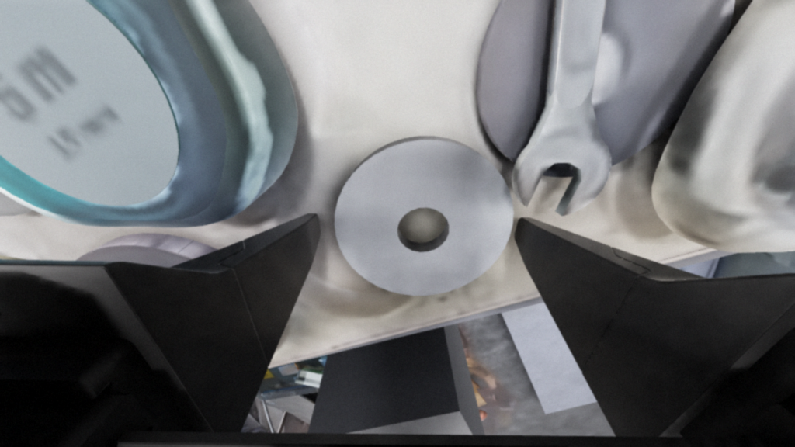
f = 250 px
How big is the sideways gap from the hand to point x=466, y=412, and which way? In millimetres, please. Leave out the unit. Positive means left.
-52
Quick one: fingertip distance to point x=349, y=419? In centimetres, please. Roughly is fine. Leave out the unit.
21
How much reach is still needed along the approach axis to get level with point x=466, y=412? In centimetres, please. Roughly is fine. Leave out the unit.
2
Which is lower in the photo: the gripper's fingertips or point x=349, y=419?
point x=349, y=419
